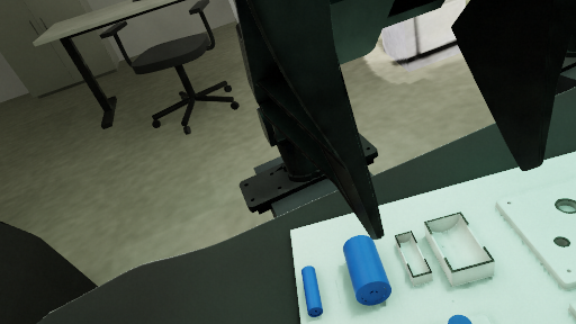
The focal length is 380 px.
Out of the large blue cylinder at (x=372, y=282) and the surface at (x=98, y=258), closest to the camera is the large blue cylinder at (x=372, y=282).
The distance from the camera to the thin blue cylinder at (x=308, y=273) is 37.6 cm.
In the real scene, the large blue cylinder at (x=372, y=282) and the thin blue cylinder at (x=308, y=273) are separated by 7.3 cm, point to point.
